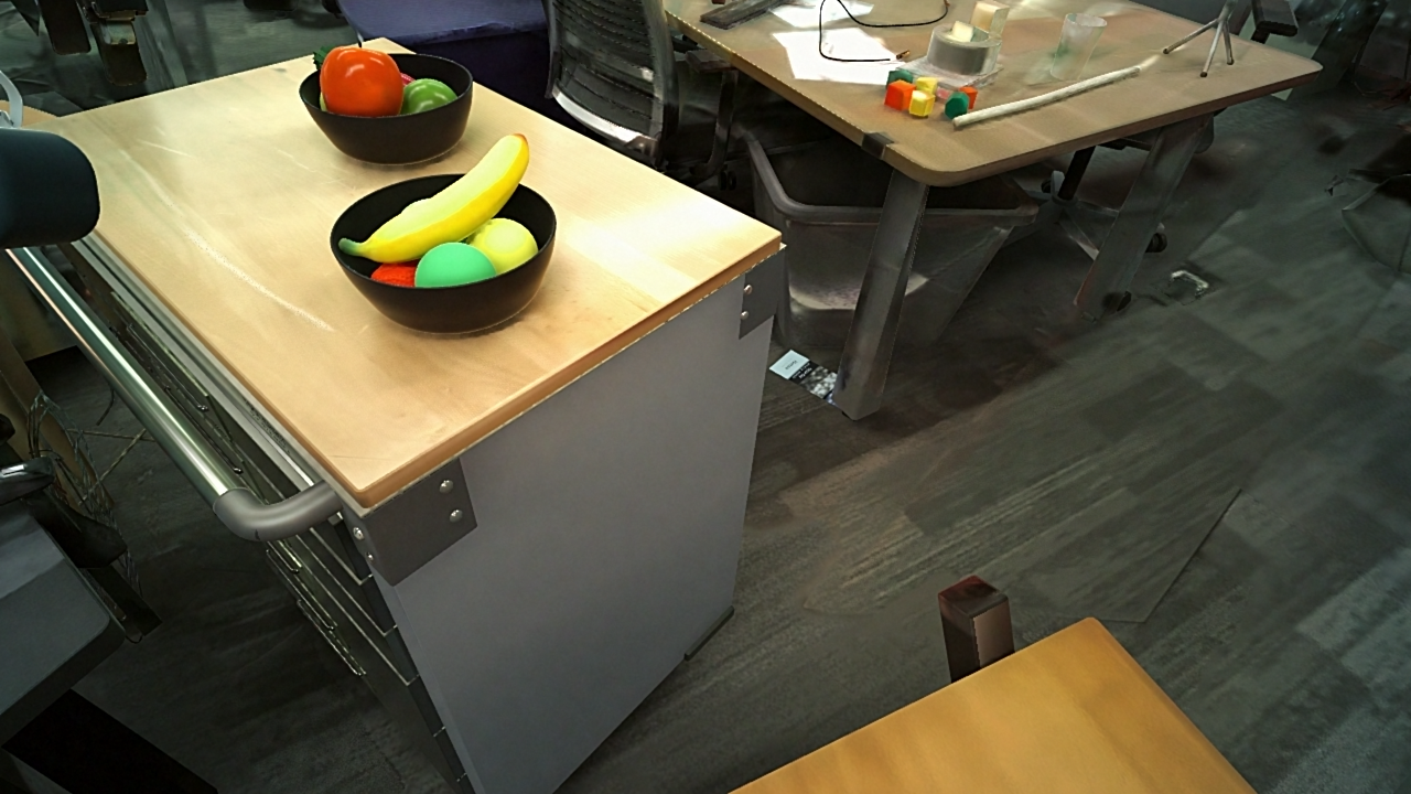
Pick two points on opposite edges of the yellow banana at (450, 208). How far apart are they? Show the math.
True span ≈ 15.4 cm
Endpoints: (370, 259), (529, 160)
Span in the image = √((529 − 370)² + (259 − 160)²) = 187 px
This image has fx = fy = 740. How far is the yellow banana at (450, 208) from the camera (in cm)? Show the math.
Depth = focal length × true span / span in the image = 740 × 15.4 / 187 = 60.9 cm
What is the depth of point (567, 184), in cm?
77.4
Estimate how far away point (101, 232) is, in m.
0.670
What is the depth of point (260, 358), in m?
0.561
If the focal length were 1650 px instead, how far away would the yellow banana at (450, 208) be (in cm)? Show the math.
Depth = focal length × true span / span in the image = 1650 × 15.4 / 187 = 135.9 cm
